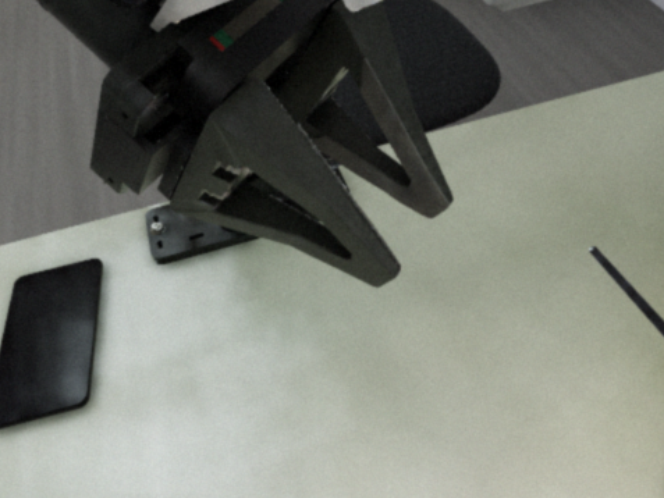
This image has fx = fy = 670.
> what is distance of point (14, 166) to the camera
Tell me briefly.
Point (14, 166) sits about 188.4cm away.
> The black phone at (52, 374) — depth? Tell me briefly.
The depth is 54.1cm.
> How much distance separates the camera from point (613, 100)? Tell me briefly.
Around 72.8cm.
